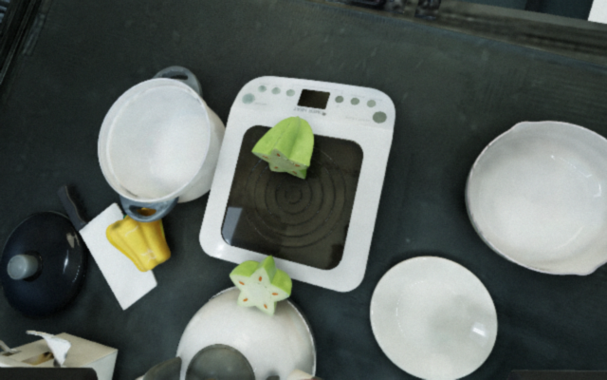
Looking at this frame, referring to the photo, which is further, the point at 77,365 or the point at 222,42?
the point at 222,42

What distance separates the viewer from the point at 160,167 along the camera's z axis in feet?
1.131

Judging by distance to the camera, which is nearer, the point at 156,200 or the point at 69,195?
the point at 156,200

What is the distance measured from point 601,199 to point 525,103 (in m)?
0.098

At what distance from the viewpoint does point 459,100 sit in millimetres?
292

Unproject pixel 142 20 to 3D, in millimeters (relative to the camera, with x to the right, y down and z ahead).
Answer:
(-194, -204, 380)

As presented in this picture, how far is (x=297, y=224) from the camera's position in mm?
274

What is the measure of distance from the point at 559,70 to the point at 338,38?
0.202 metres

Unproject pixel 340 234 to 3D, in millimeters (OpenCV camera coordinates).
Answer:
(32, 37, 266)

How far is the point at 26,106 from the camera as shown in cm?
40.1

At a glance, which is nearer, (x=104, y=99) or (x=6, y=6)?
(x=104, y=99)

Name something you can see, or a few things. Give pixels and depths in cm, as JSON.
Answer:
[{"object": "toy frying pan", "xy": [532, 210], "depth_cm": 26.6}, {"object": "toy pot lid", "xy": [57, 263], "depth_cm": 34.4}, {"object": "toy plate", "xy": [435, 340], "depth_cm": 26.8}]

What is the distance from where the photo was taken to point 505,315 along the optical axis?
26.3cm

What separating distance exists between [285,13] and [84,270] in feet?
1.165

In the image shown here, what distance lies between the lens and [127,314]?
13.19 inches

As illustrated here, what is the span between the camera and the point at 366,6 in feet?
1.058

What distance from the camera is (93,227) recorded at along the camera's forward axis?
13.73 inches

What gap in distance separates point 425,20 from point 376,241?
22.1 centimetres
